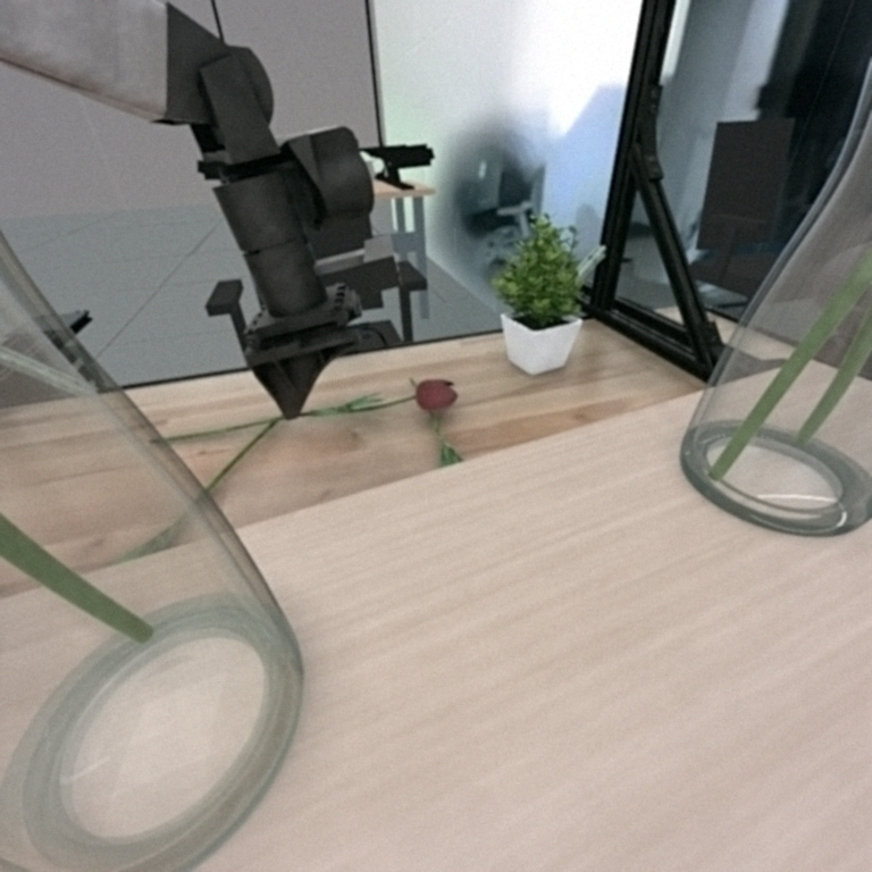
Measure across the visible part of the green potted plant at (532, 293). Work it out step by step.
Physical span ≈ 9.5 cm
Edges: (499, 299), (579, 287)
Span in the image = √((579 - 499)² + (299 - 287)²) = 81 px
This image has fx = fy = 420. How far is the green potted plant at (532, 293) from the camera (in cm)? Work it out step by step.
Depth = focal length × physical span / span in the image = 420 × 9.5 / 81 = 49.3 cm
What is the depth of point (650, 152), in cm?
53.2
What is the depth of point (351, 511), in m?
0.15
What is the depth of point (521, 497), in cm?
15.3
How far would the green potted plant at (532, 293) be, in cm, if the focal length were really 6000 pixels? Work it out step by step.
Depth = focal length × physical span / span in the image = 6000 × 9.5 / 81 = 703.7 cm
